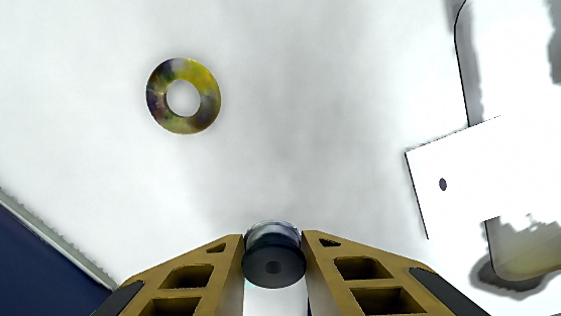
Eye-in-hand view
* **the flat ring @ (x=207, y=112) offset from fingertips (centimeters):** left 3.0, up 3.3 and forward 5.2
